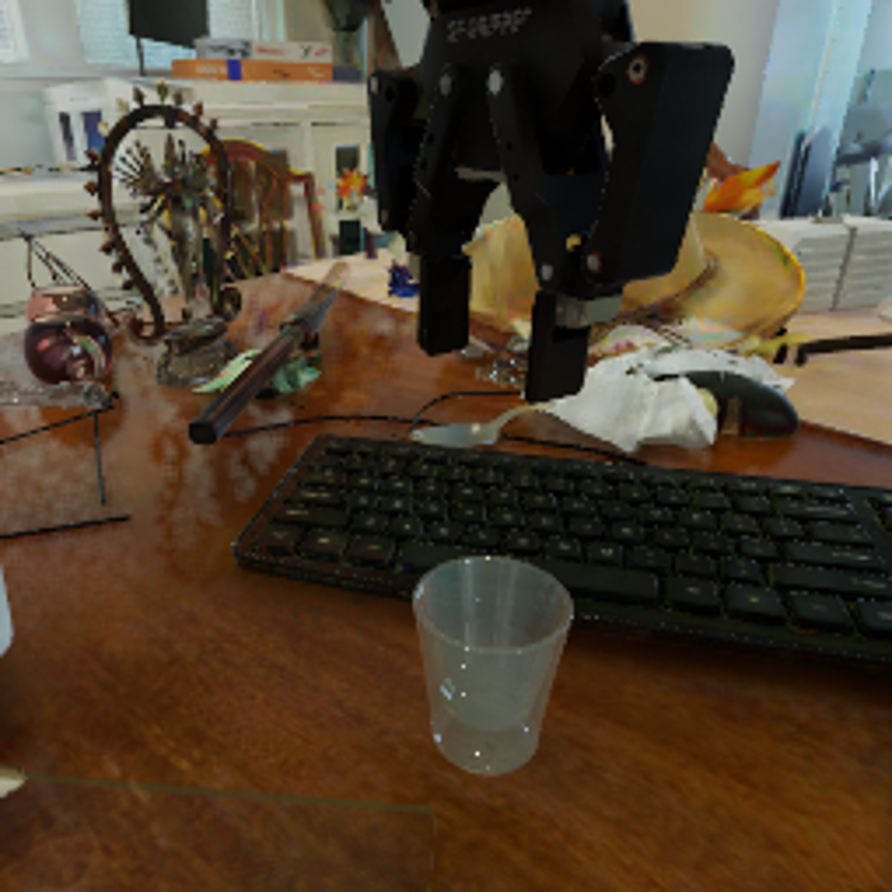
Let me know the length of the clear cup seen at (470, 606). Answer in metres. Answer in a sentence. At its longest, the clear cup seen at (470, 606) measures roughly 0.072 m.
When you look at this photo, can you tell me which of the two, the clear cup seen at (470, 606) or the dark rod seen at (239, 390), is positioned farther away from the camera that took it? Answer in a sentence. Comparing the clear cup seen at (470, 606) with the dark rod seen at (239, 390), the object at greater depth is the dark rod.
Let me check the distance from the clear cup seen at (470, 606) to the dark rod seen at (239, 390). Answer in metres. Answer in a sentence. Going straight from the clear cup seen at (470, 606) to the dark rod seen at (239, 390) covers 0.237 m.
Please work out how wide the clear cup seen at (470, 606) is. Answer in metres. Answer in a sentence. The clear cup seen at (470, 606) measures 0.043 m across.
